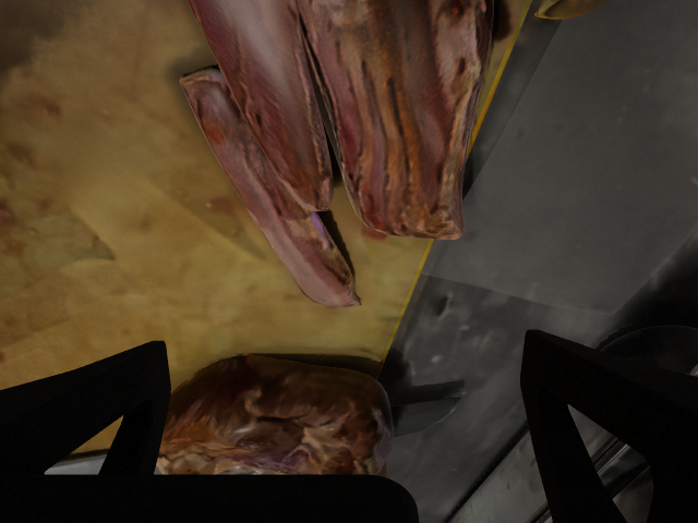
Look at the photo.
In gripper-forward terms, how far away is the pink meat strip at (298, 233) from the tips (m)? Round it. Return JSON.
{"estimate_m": 0.19}
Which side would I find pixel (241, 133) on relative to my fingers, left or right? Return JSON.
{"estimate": "left"}
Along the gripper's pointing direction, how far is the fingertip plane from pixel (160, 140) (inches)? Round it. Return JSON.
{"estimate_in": 8}
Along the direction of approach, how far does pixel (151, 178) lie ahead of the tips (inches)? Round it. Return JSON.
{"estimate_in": 8}
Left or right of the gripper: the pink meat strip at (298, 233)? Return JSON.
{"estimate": "left"}
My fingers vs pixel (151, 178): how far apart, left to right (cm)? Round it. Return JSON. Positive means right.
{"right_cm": -10}
